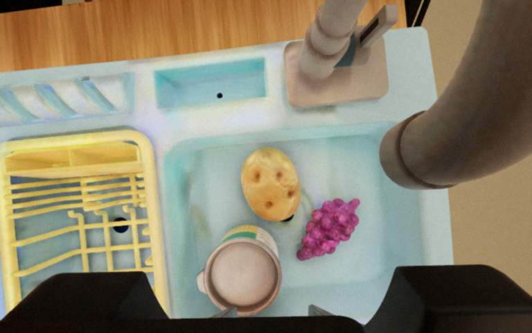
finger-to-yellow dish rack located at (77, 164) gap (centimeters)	19.0
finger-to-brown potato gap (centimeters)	10.5
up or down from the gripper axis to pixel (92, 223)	down
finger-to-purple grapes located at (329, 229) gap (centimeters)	10.3
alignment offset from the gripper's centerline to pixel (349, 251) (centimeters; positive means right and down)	[8.3, 4.6]
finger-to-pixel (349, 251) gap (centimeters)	14.4
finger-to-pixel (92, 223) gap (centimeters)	21.8
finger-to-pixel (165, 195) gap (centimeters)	12.4
